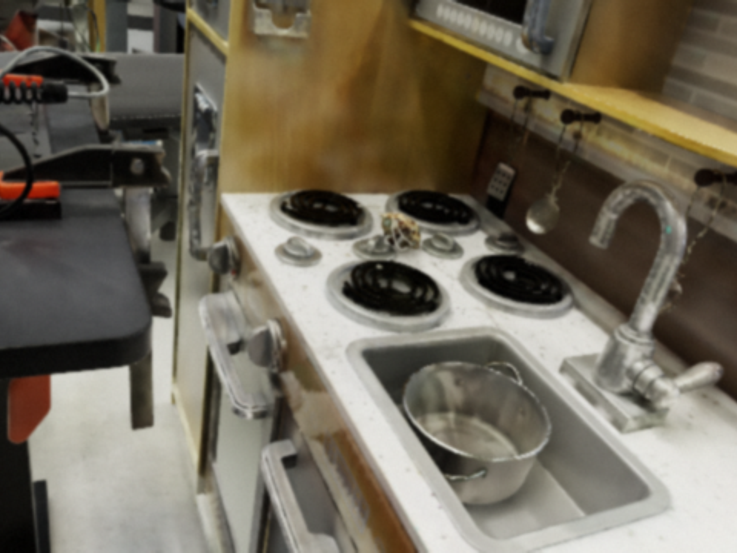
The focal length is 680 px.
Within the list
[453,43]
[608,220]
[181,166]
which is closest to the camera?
[608,220]

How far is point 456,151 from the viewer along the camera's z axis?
1005 mm

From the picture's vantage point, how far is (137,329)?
0.360 metres

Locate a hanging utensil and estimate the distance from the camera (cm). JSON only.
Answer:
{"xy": [532, 212], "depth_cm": 82.2}

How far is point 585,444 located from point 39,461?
979mm

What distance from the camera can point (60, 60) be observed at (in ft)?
2.155

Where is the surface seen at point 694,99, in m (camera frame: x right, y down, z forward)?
(0.315, -0.171, 0.652)

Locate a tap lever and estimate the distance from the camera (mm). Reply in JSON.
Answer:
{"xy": [644, 384], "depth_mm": 572}

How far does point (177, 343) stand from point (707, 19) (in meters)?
1.019

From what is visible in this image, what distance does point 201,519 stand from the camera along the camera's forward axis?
1.098 metres

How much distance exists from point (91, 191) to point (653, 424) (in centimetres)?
50.0

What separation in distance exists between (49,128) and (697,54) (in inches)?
23.70

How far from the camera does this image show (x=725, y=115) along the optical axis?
24.53 inches

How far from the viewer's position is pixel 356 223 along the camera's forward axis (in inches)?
33.36

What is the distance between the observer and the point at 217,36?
34.12 inches

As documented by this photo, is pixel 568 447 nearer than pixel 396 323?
Yes

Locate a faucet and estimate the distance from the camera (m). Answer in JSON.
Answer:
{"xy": [651, 300], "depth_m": 0.567}

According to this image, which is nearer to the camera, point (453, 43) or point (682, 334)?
point (682, 334)

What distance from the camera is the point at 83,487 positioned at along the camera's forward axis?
45.18 inches

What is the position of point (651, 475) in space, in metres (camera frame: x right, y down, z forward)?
(0.224, 0.157, 0.534)
